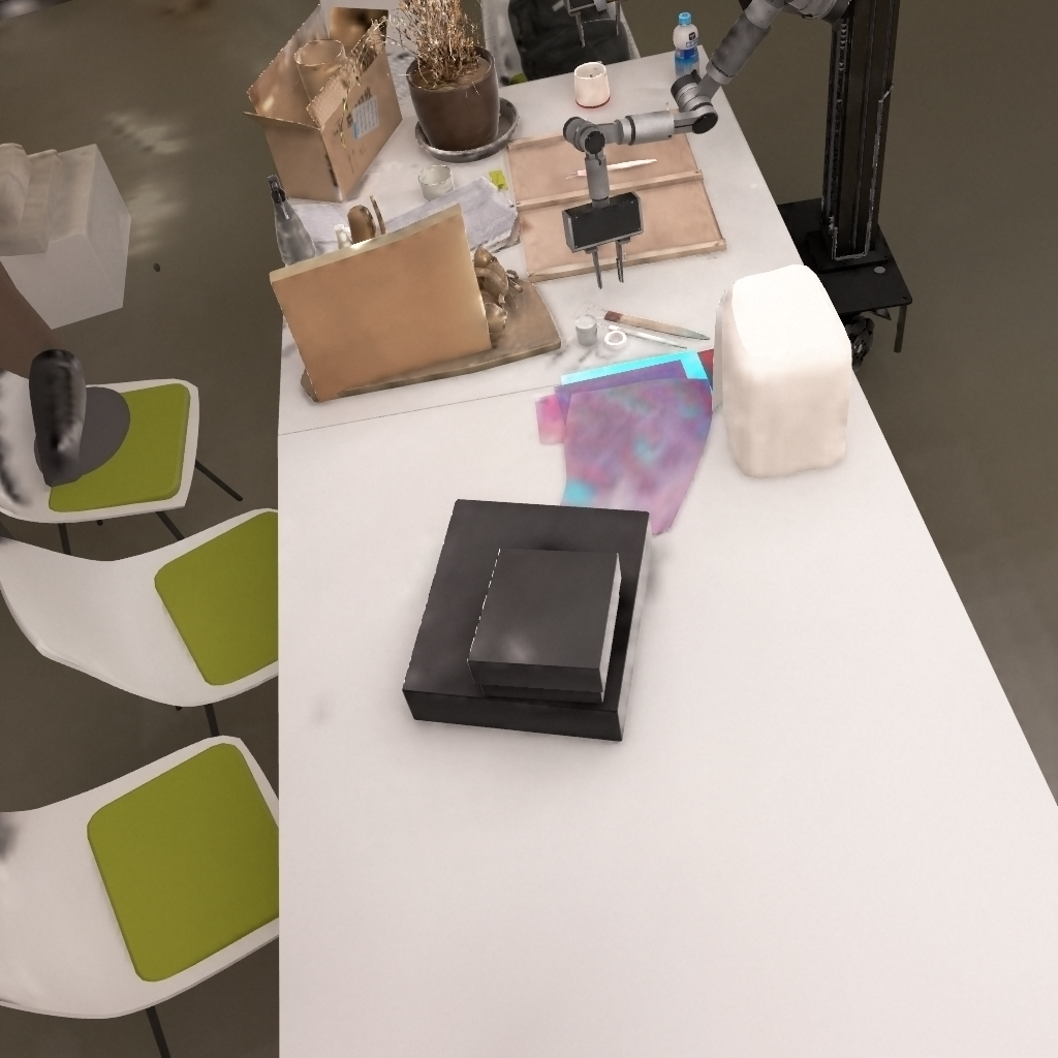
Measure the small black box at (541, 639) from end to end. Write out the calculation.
Physical size ≈ 24.1 cm
Opposite edges: (538, 699), (548, 550)
Size in pixels = sqrt((548 - 538)^2 + (699 - 550)^2) = 149 px
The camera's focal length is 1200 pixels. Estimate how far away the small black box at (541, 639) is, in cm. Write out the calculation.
Distance from the camera = focal length * physical size / size in pixels = 1200 * 24.1 / 149 = 194.1 cm
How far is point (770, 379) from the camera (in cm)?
207.6
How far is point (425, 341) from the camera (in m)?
2.514
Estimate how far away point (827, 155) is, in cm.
310.3
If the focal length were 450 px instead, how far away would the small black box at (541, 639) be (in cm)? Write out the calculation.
Distance from the camera = focal length * physical size / size in pixels = 450 * 24.1 / 149 = 72.8 cm
